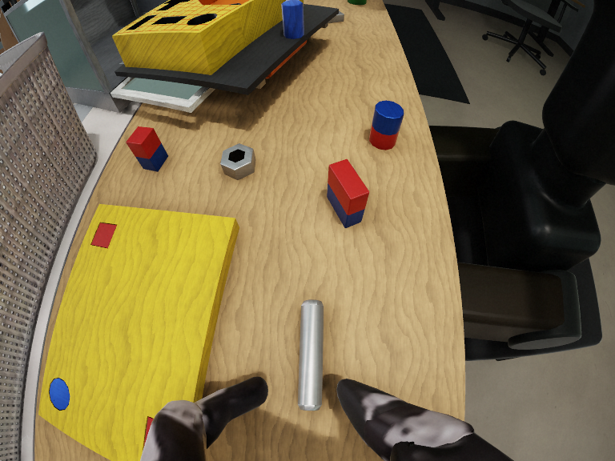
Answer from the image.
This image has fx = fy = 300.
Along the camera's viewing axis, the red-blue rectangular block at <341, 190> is 6 in out.
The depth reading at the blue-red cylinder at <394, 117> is 7 in.
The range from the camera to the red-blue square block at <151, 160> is 8 in.
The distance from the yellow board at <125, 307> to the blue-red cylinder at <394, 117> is 8 in.
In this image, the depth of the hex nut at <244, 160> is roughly 7 in.
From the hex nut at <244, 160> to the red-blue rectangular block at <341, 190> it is 3 in.
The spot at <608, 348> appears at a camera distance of 29 in.
